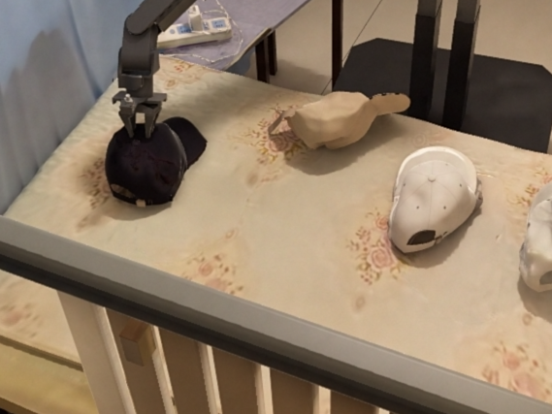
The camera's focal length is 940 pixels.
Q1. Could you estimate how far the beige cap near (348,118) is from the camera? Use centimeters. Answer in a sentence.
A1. In camera coordinates, the beige cap near (348,118) has a depth of 199 centimeters.

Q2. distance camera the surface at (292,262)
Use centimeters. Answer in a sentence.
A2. The depth of the surface at (292,262) is 188 centimeters.

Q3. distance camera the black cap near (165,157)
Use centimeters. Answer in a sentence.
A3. The depth of the black cap near (165,157) is 195 centimeters.

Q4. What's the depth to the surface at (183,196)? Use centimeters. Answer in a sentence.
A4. In this image, the depth of the surface at (183,196) is roughly 201 centimeters.

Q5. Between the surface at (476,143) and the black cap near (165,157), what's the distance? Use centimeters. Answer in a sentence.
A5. The black cap near (165,157) lies at a distance from the surface at (476,143) of about 69 centimeters.

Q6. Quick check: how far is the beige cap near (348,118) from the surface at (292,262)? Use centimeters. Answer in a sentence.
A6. Measured point to point, the beige cap near (348,118) and the surface at (292,262) are 34 centimeters apart.

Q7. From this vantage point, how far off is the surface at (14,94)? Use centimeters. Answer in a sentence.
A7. Seen from the camera, the surface at (14,94) lies at a depth of 191 centimeters.

